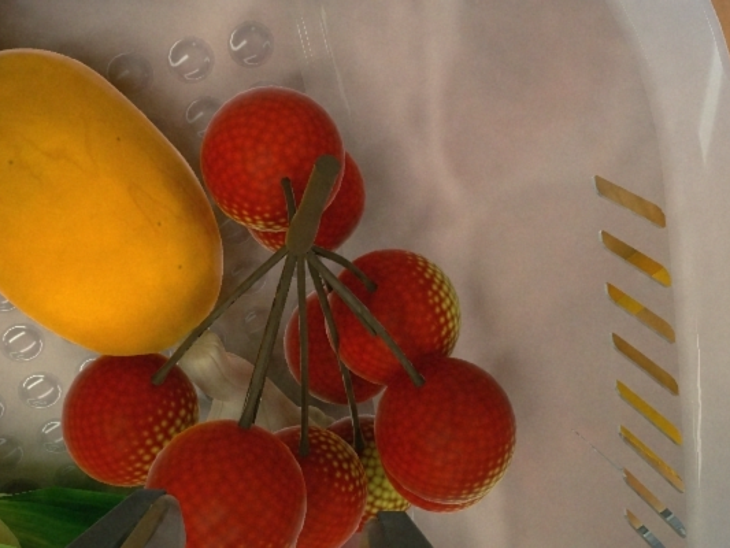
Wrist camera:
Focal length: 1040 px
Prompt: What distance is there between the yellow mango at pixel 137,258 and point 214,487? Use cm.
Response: Approximately 6.5 cm

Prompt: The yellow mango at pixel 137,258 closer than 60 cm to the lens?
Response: Yes

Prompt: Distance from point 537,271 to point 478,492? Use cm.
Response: Approximately 6.0 cm

